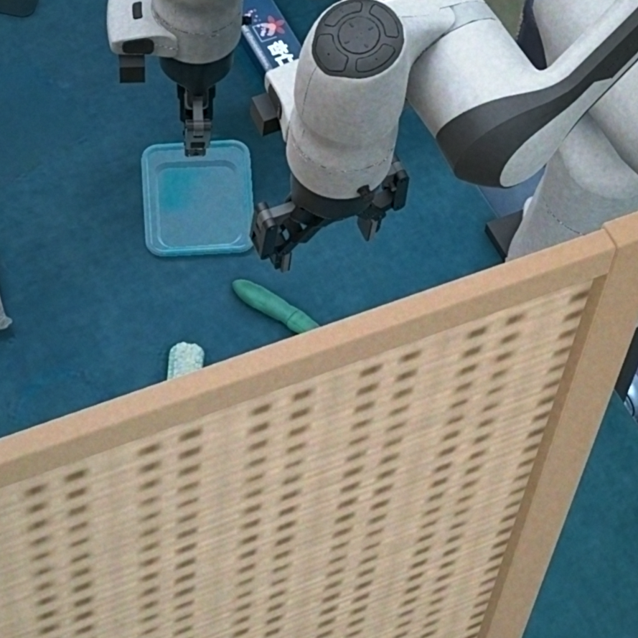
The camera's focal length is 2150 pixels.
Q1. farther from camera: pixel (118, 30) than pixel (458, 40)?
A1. yes

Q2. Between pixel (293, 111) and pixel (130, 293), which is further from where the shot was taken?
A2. Measured from the camera, the farther of pixel (130, 293) and pixel (293, 111) is pixel (130, 293).

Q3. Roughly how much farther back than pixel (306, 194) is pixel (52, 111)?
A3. Taking pixel (306, 194) as the reference, pixel (52, 111) is farther away by 1.8 feet.

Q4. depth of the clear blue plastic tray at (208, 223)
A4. Seen from the camera, the clear blue plastic tray at (208, 223) lies at a depth of 7.4 feet.

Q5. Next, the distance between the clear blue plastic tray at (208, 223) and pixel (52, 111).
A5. The clear blue plastic tray at (208, 223) and pixel (52, 111) are 0.7 feet apart.

